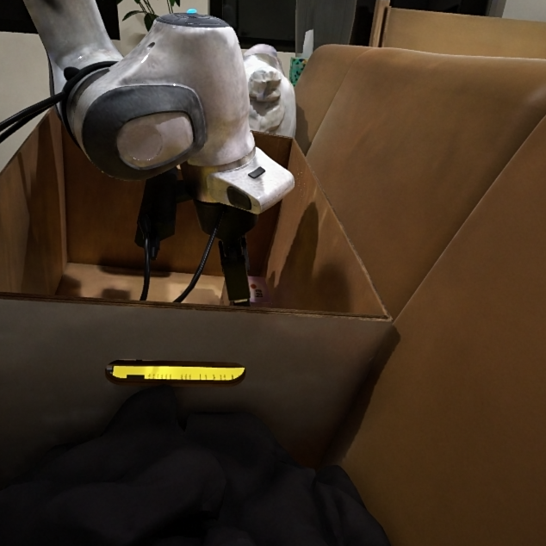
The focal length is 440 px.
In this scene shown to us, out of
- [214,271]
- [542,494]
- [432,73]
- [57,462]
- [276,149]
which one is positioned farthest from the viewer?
[214,271]

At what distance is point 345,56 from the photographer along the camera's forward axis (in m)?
0.925

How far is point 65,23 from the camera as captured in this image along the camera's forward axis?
0.424 m

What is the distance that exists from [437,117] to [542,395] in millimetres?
300

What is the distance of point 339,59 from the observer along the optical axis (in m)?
0.949

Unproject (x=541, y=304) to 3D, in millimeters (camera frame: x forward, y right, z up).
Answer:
(235, 142, -17)

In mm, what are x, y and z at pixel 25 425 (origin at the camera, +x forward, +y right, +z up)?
(333, -186, -114)

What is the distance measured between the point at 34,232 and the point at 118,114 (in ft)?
0.678

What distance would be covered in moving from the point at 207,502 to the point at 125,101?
0.317m

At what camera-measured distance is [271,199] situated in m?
0.467

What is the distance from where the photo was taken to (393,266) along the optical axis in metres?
0.413

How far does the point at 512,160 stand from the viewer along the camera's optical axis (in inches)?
12.31

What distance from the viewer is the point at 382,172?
489 millimetres

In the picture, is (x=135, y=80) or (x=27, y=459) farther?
(x=135, y=80)

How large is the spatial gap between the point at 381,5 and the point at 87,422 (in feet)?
6.541

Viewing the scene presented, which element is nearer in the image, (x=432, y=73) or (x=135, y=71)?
(x=135, y=71)

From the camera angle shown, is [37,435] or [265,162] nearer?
[37,435]

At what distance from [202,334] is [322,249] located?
21.8 centimetres

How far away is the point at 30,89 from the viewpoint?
6.448 ft

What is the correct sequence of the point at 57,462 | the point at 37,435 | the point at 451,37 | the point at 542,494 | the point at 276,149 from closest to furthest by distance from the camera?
the point at 542,494, the point at 57,462, the point at 37,435, the point at 276,149, the point at 451,37

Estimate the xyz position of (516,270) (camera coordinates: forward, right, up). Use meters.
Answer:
(0.261, 0.143, 0.001)

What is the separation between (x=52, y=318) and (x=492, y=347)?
0.867 feet

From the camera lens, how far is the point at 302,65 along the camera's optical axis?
1685 millimetres
